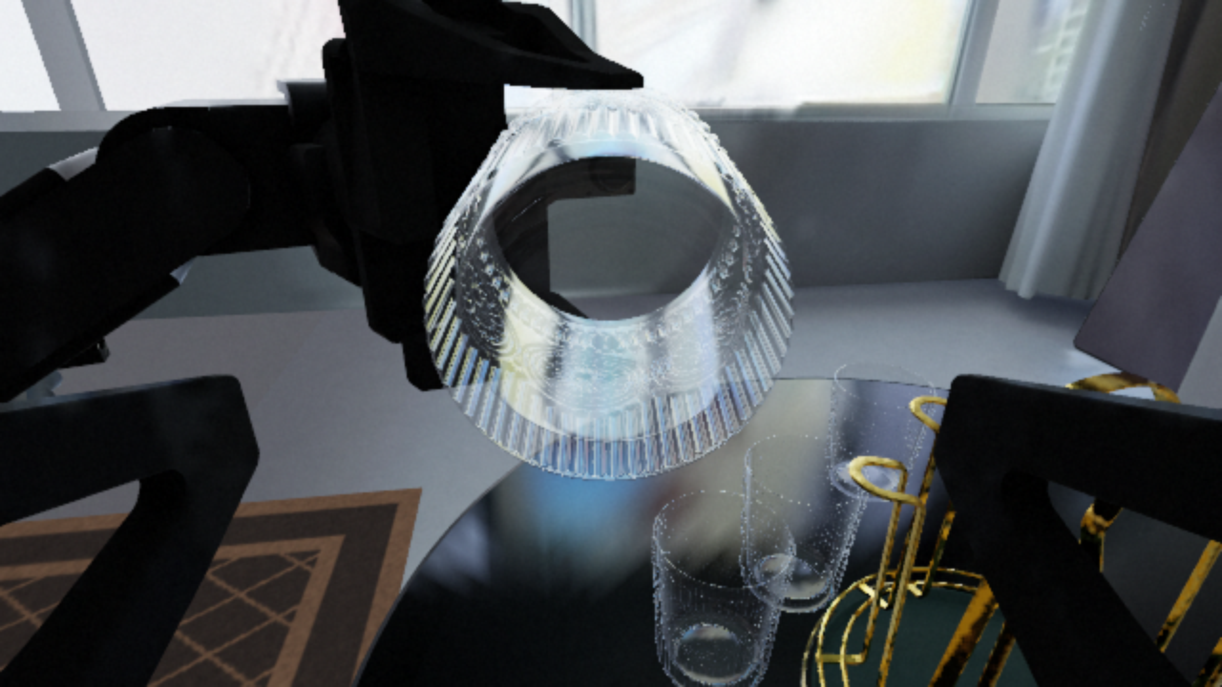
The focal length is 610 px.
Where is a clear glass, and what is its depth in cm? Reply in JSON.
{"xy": [613, 262], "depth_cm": 10.4}
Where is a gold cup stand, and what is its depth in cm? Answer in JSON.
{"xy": [932, 626], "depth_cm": 39.5}
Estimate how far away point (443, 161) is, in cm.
22.5
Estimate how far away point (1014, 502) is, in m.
0.073
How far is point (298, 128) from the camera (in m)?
0.233
